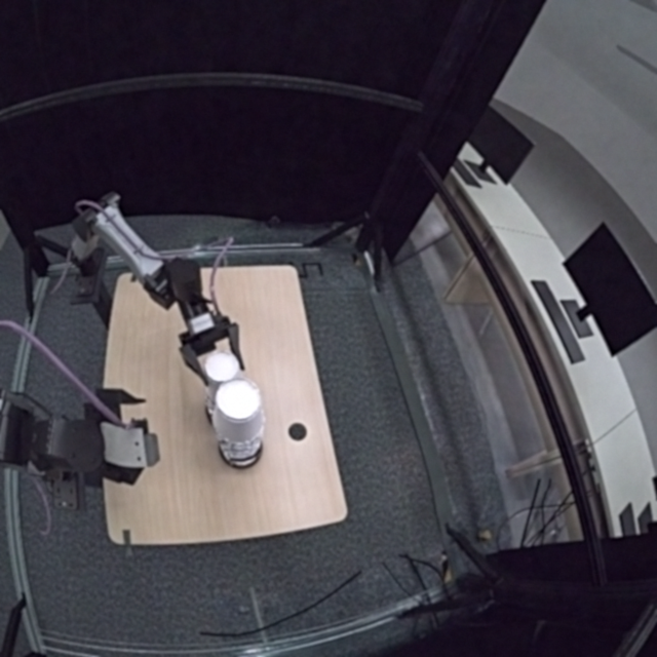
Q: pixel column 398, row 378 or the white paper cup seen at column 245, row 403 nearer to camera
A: the white paper cup seen at column 245, row 403
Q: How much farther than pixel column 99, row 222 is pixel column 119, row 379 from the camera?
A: around 0.229 m
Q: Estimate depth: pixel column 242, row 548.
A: around 1.165 m
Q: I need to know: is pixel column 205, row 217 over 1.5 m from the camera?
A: yep
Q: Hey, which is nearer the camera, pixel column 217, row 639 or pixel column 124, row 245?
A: pixel column 124, row 245
